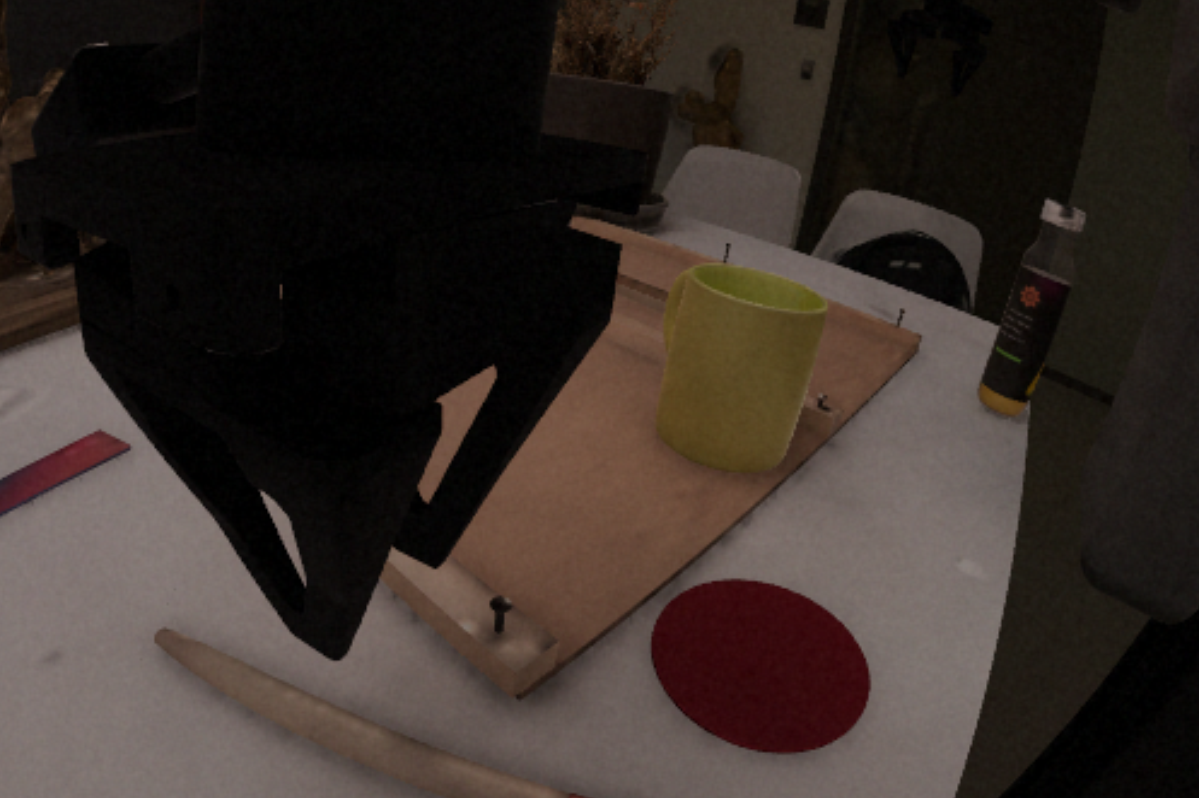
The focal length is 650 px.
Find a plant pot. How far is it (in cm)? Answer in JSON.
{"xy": [587, 107], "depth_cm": 80.2}
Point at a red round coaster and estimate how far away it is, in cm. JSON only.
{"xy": [720, 635], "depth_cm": 23.8}
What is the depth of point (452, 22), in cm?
7.0
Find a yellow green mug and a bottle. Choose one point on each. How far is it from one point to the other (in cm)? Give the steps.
Yellow green mug: pixel (737, 360), depth ≈ 31.5 cm
Bottle: pixel (1007, 360), depth ≈ 47.6 cm
Gap in the image plane ≈ 28.3 cm
Depth gap = 47.6 - 31.5 = 16.1 cm
Total distance = sqrt(gap in the image plane^2 + depth gap^2) = sqrt(28.3^2 + 16.1^2) = 32.6 cm
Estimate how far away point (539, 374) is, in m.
0.124
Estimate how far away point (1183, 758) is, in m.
0.273
